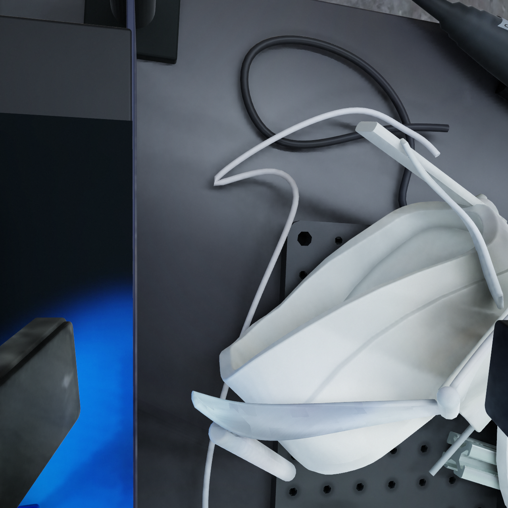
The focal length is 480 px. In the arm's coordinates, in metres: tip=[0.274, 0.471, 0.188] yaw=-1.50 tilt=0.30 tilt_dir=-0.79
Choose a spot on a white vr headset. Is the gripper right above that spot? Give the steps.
White vr headset: pixel (421, 315)
Spot straight below the gripper: (190, 275)
Gap right in the image ≈ 0.112 m
Gap up in the image ≈ -0.016 m
Image right, in the arm's axes = (cos(yaw), sin(yaw)) = (cos(-1.50), sin(-1.50)) = (0.071, -0.997)
Image up, in the arm's axes = (-sin(yaw), cos(yaw)) = (0.997, 0.071)
Move = gap right · image right + gap up · image up = 0.112 · (0.071, -0.997) + (-0.016) · (0.997, 0.071) = (-0.008, -0.113) m
New position = tip + move = (0.274, 0.471) + (-0.008, -0.113) = (0.266, 0.358) m
Distance to move = √((-0.008)² + (-0.113)²) = 0.113 m
Lined up (within 0.02 m)? 0.113 ≥ 0.02, so no
